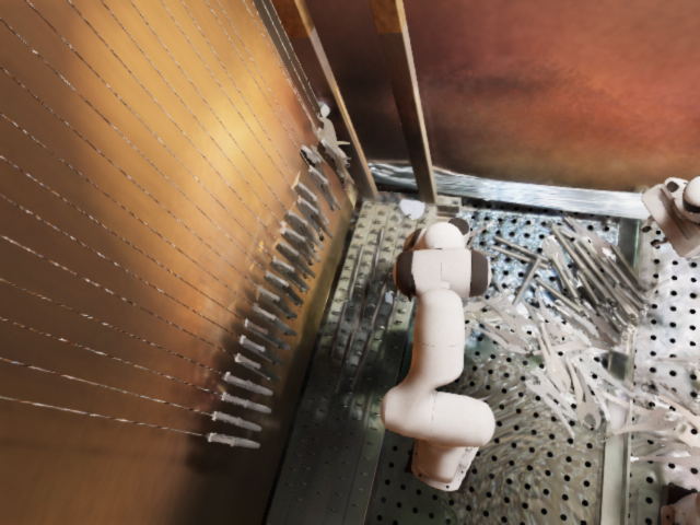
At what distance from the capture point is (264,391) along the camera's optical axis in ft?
3.850

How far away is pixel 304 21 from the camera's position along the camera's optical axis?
3.707ft

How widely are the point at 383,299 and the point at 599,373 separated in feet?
2.323

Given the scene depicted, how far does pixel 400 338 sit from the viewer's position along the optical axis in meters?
1.566

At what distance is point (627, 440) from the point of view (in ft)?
4.182

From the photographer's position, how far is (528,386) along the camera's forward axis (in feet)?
4.743

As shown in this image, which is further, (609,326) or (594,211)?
(594,211)

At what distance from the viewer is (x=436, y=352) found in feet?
3.166

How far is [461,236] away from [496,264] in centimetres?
61.8

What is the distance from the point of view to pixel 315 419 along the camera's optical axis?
4.999ft

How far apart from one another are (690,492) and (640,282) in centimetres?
58.6

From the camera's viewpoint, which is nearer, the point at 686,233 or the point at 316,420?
the point at 686,233

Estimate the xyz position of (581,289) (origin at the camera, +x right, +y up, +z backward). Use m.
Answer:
(0.750, -0.087, -1.501)

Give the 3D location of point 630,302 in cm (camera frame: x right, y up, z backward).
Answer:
(88.6, -12.6, -146.2)

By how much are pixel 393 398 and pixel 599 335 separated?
75.8cm

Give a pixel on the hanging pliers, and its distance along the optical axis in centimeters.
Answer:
[245,341], 109.1 centimeters

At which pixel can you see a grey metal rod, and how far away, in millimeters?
(566,281), 1522 millimeters

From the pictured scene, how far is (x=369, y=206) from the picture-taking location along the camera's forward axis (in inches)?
72.15

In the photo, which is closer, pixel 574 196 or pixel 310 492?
pixel 310 492
